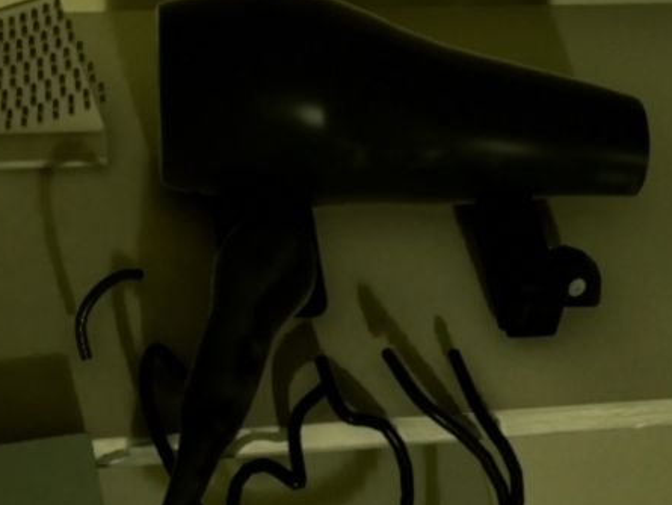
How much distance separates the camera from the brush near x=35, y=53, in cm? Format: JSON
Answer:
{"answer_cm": 75.5}
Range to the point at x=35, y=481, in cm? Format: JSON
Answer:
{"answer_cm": 63.8}
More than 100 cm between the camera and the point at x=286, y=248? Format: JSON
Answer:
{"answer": false}
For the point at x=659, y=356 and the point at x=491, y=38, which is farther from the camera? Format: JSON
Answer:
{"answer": "point at x=491, y=38"}
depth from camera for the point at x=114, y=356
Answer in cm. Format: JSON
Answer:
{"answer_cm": 70.6}
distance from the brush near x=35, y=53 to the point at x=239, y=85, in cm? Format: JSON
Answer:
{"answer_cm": 10.8}
